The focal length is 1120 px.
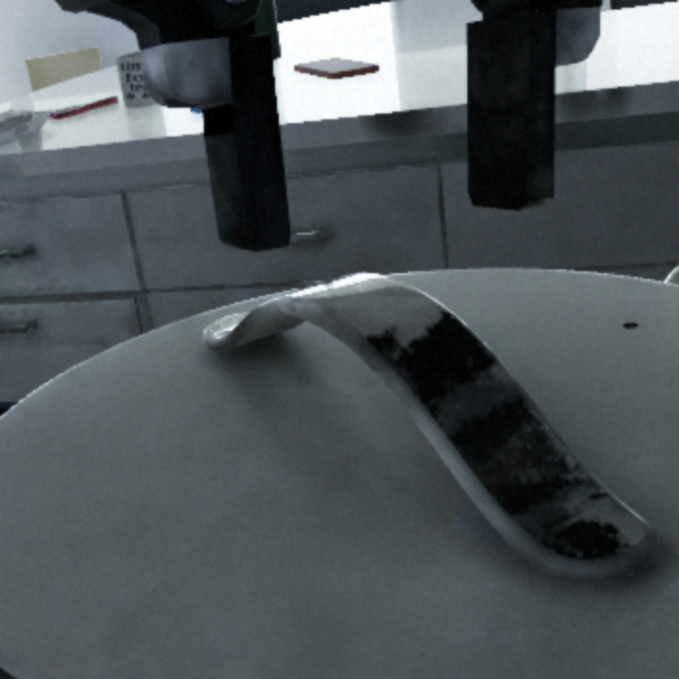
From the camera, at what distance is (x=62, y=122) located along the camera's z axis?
2031mm

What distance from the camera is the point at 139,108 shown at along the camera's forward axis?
2.033m

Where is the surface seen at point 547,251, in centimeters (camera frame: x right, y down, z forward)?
(28.7, -11.9, 163.8)

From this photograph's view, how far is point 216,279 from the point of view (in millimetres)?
1793

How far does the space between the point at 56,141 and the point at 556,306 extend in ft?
5.401

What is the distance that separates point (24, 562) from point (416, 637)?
3.19 inches

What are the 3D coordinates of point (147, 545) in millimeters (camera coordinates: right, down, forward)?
(-37, 39, 210)

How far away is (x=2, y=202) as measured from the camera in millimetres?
1859

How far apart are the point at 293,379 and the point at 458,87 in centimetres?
148.7

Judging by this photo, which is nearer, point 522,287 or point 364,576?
point 364,576

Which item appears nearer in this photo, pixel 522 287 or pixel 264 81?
pixel 264 81

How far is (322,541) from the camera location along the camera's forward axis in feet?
0.669

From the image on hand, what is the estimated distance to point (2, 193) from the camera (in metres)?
1.863

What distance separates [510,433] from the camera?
20.7 centimetres

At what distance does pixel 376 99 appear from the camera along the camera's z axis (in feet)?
5.654

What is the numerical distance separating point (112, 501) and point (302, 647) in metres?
0.068
